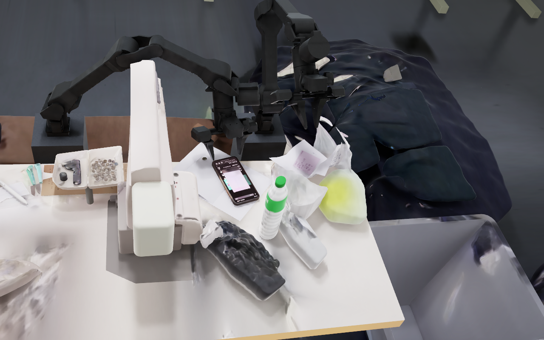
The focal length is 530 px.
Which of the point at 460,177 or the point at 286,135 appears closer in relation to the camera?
the point at 460,177

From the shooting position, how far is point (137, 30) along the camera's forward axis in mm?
3216

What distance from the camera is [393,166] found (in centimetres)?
218.2

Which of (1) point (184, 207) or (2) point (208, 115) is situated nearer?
(1) point (184, 207)

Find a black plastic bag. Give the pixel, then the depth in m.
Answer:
(246, 259), 1.290 m

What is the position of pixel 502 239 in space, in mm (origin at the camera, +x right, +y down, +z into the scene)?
(830, 249, 1925)

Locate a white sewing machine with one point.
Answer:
[157, 244]

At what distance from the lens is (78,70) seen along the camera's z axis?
9.459 ft

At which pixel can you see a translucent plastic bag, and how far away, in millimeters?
(335, 205), 1465 millimeters

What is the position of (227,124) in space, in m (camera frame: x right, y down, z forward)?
(-0.123, -0.124, 1.462)

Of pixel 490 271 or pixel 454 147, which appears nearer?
pixel 490 271

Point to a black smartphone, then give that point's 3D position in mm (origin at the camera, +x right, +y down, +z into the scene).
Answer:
(232,182), at (-113, 37, 1536)

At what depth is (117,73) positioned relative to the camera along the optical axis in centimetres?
292.3

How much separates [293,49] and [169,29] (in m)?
2.126

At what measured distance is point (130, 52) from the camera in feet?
4.405

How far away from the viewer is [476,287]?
1974mm

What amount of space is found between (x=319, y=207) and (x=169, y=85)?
65.81 inches

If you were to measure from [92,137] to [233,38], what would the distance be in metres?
1.604

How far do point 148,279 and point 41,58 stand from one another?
2055 mm

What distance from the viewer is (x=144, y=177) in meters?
1.127

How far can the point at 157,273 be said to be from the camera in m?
1.314
